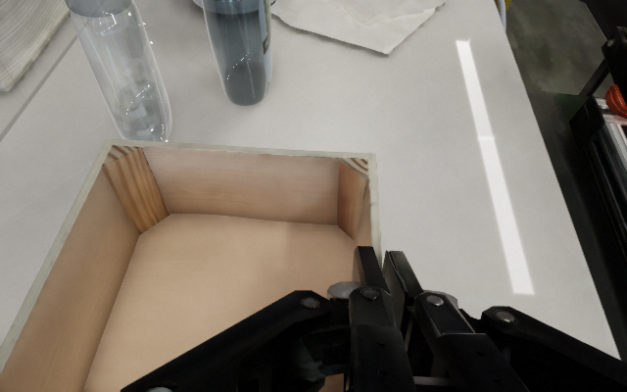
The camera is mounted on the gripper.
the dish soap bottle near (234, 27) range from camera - 0.30 m
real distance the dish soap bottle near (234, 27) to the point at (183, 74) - 0.12 m
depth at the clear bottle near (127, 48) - 0.27 m
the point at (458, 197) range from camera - 0.33 m
